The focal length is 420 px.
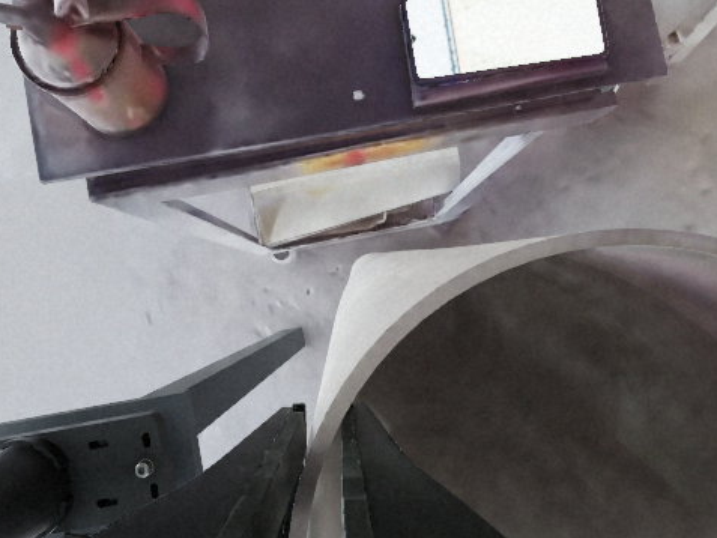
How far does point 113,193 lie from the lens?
0.384 metres

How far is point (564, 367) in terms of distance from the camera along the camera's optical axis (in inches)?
7.69

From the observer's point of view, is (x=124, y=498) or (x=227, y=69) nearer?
(x=124, y=498)

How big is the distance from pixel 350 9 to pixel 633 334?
13.26 inches

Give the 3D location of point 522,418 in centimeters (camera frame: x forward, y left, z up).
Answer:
(21.7, -8.3, -7.5)

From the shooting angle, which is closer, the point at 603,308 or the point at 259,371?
the point at 603,308

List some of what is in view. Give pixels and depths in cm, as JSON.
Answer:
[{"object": "red oil can", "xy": [63, 42], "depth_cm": 25.7}, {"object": "mobile phone", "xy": [555, 48], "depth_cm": 34.8}]

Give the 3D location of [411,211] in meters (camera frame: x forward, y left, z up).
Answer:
(1.106, -0.137, 0.151)

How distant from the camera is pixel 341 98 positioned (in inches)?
13.87

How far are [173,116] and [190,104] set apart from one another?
0.017 m

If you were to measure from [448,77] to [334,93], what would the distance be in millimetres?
94

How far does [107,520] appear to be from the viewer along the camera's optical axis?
0.293m

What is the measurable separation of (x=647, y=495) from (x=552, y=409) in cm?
6.5

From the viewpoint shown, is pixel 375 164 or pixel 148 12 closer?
pixel 148 12

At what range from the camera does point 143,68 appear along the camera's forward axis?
30.5 centimetres

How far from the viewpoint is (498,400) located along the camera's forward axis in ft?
0.814

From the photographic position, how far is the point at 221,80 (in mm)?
349

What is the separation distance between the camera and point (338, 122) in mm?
352
